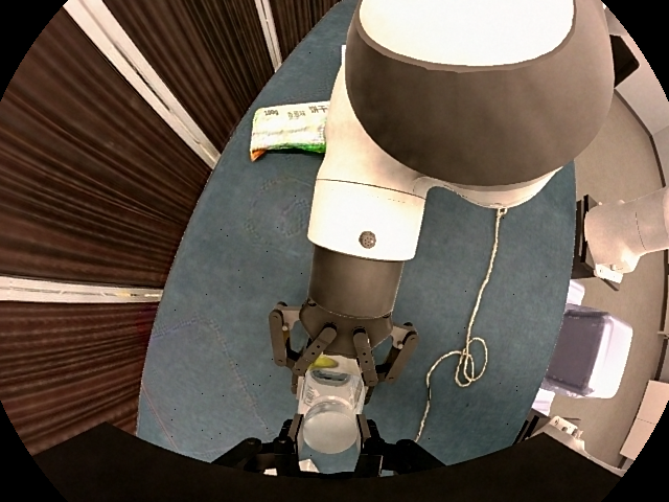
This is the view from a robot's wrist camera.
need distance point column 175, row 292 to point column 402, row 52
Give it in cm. about 42.0 cm
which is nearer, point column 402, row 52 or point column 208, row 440 point column 402, row 52
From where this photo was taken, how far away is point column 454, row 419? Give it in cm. about 31.7 cm
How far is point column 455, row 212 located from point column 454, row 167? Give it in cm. about 34.2 cm
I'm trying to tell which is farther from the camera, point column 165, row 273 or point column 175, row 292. point column 165, row 273
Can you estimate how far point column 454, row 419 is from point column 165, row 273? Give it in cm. about 108.9 cm
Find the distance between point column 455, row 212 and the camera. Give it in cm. about 36.5 cm
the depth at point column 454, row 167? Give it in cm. about 6.4 cm
